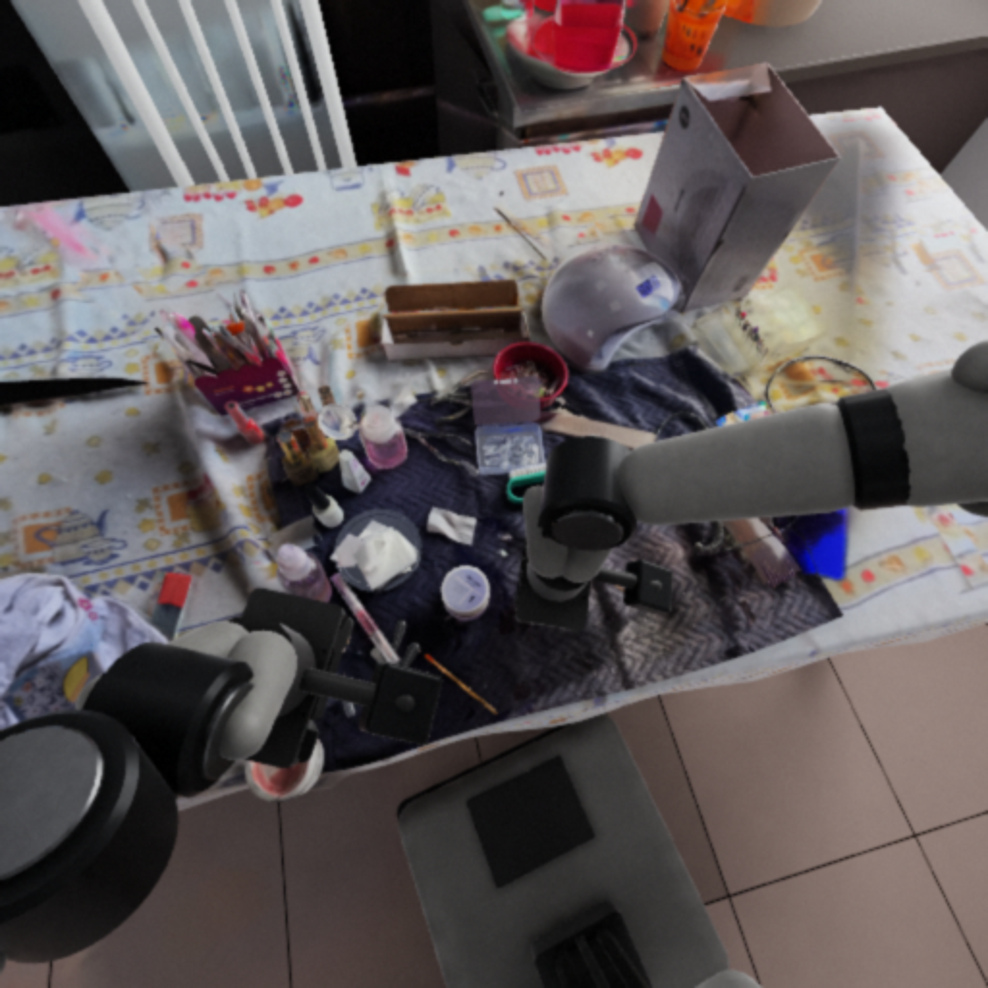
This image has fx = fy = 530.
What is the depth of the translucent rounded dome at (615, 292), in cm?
69.4
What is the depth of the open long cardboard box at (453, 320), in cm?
75.5
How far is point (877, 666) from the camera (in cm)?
133.3
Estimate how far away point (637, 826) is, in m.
0.998
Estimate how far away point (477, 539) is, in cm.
63.9
